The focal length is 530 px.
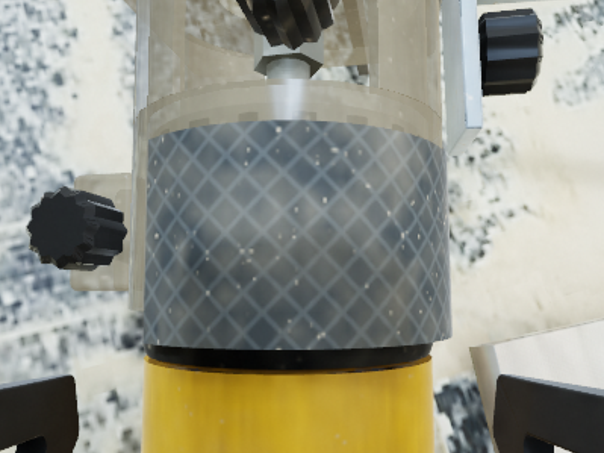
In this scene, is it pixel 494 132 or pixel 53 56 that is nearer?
pixel 53 56

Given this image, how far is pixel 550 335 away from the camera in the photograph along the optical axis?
17.2cm

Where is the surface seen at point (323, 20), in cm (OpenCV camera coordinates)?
(0.3, -3.2, 8.3)

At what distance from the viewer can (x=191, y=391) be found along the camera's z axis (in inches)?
3.86

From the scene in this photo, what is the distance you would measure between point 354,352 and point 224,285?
2.7 centimetres

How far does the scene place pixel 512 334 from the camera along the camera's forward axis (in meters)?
0.19

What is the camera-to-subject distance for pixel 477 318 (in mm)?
188

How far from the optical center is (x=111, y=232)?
0.11 meters

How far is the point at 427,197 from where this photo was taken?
106 mm

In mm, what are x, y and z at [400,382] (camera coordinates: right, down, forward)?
(19, 30, 102)

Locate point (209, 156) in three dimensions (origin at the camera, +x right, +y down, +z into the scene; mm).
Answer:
(-17, -13, 96)

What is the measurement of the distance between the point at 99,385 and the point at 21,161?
0.08 meters

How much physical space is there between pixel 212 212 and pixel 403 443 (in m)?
0.06

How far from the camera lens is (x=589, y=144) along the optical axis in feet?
0.71

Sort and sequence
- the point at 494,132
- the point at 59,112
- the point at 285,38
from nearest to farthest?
the point at 285,38 < the point at 59,112 < the point at 494,132

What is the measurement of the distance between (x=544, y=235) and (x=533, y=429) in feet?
0.40

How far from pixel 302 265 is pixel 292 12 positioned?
4.0cm

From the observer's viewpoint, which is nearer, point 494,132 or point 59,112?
point 59,112

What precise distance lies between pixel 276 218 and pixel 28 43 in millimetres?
140

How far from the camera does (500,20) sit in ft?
0.41

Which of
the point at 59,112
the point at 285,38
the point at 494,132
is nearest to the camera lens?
the point at 285,38

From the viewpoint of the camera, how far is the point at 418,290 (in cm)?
10.1

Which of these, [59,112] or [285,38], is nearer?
[285,38]
